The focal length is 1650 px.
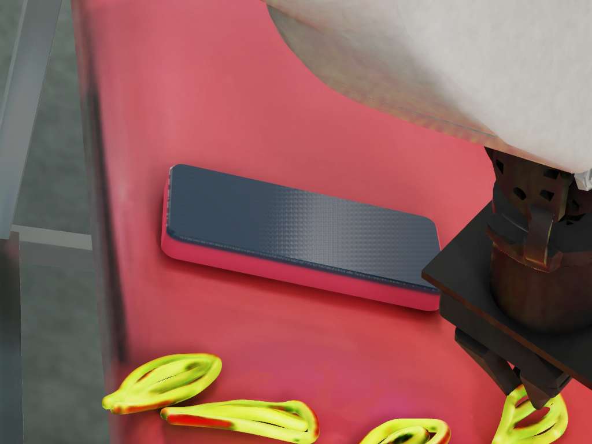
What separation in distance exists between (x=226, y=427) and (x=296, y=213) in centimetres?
18.5

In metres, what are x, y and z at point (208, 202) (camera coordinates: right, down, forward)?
(-0.048, -0.011, 0.917)

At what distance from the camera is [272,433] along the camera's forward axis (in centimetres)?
78.7

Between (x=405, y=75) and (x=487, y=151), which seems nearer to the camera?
(x=405, y=75)

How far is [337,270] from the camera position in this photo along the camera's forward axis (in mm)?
900

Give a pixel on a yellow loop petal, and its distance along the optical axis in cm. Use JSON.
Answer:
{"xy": [180, 388], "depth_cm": 79.5}

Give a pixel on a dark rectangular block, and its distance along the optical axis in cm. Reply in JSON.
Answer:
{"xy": [316, 258], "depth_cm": 90.1}

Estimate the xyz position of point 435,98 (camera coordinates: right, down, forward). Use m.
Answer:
(0.048, -0.042, 0.564)

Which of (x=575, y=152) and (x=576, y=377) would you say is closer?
(x=575, y=152)

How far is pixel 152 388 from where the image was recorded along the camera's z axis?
31.04 inches

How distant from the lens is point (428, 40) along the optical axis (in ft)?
1.773

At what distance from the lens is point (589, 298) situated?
2.442ft

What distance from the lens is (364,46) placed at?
21.81 inches

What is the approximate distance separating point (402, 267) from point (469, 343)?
0.129 metres

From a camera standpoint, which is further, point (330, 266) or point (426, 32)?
point (330, 266)

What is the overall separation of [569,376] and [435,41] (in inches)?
11.20

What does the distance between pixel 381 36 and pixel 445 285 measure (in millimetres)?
256

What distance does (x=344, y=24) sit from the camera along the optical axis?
1.781 feet

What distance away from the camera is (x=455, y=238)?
0.796 metres
